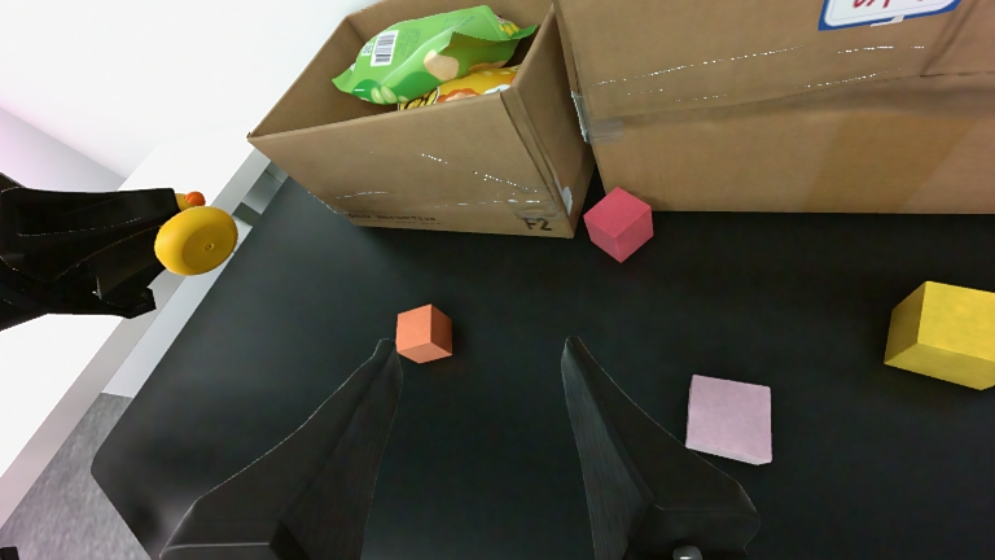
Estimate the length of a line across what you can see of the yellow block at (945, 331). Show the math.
Real span ≈ 4.8 cm
Edge pixels: (937, 378), (954, 286)
Span in pixels = √((954 - 937)² + (378 - 286)²) = 94 px
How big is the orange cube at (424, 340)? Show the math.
Real span ≈ 5.0 cm
Edge pixels: (424, 305), (424, 361)
Span in pixels = 361 - 305 = 56 px
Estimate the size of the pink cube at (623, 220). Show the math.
Real span ≈ 5.2 cm
Edge pixels: (596, 244), (645, 202)
Span in pixels = √((645 - 596)² + (244 - 202)²) = 65 px
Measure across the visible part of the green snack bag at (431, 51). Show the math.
Real span ≈ 20.7 cm
Edge pixels: (336, 86), (512, 22)
Span in pixels = √((512 - 336)² + (86 - 22)²) = 187 px
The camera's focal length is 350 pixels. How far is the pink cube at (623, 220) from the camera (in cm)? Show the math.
Distance = focal length · real span / span in pixels = 350 · 5.2 / 65 = 28.0 cm
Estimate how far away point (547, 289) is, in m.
0.299
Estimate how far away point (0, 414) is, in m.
0.516
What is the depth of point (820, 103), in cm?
17.2
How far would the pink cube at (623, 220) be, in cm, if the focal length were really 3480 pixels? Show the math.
Distance = focal length · real span / span in pixels = 3480 · 5.2 / 65 = 278.4 cm
